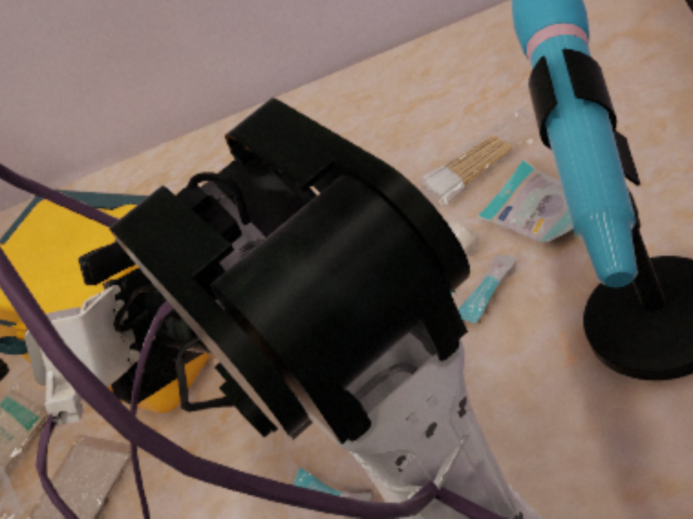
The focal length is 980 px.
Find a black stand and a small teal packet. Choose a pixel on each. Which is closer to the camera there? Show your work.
Black stand: at (684, 309), depth ≈ 72.5 cm
Small teal packet: at (465, 311), depth ≈ 84.9 cm
Depths: 72.5 < 84.9
Closer: black stand
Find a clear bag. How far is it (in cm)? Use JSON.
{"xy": [10, 421], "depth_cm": 104.2}
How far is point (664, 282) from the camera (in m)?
0.751
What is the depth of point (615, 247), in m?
0.493
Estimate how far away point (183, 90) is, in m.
1.277
